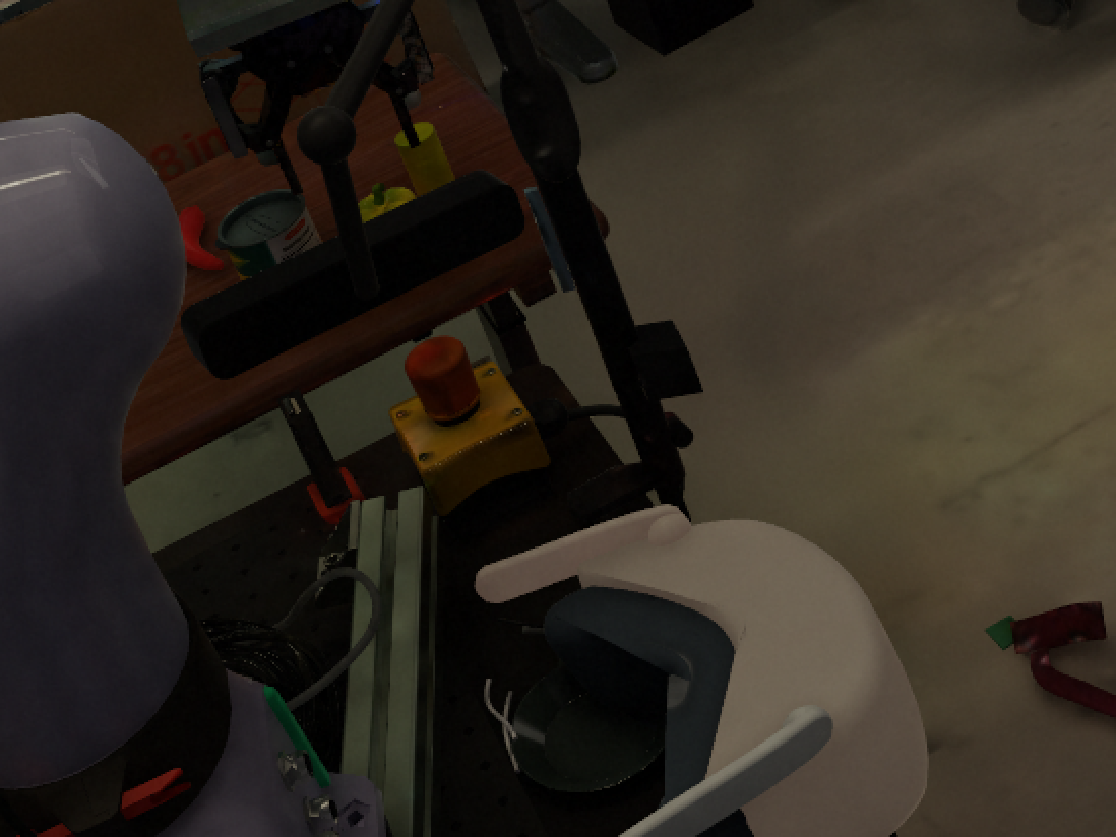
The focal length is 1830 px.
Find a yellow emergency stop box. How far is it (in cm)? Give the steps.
Position in the image: (476, 435)
Opposite edges: (432, 337), (528, 507)
Apparent size = √((528 - 432)² + (507 - 337)²) = 195 px
Actual size ≈ 11.6 cm
Distance = focal length · actual size / apparent size = 1830 · 11.6 / 195 = 108.9 cm
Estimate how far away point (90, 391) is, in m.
0.656
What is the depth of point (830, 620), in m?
0.828
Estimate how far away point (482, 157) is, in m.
1.349
